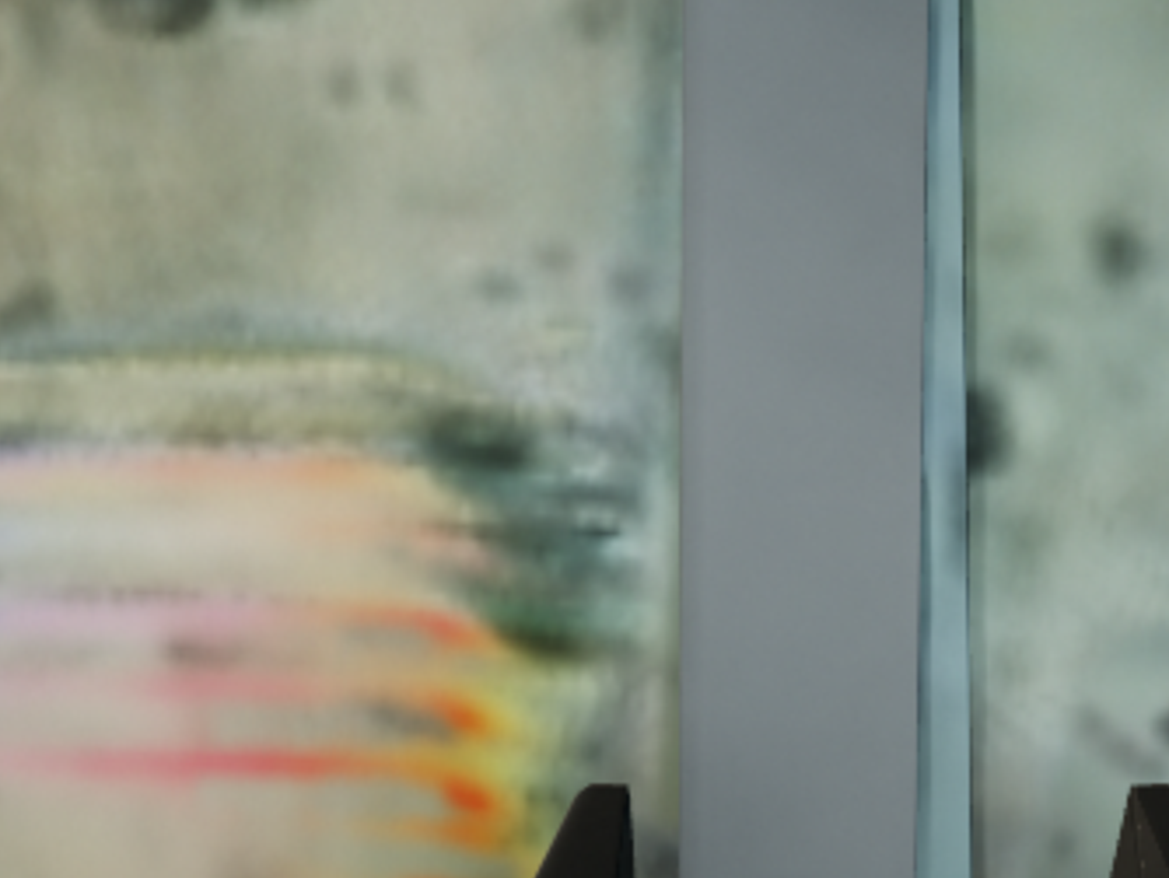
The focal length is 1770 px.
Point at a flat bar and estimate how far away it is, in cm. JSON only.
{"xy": [936, 522], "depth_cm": 14.0}
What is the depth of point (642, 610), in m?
0.143
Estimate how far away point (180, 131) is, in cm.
14.0
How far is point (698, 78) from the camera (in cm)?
13.5
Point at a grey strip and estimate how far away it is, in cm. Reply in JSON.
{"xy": [820, 795], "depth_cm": 13.9}
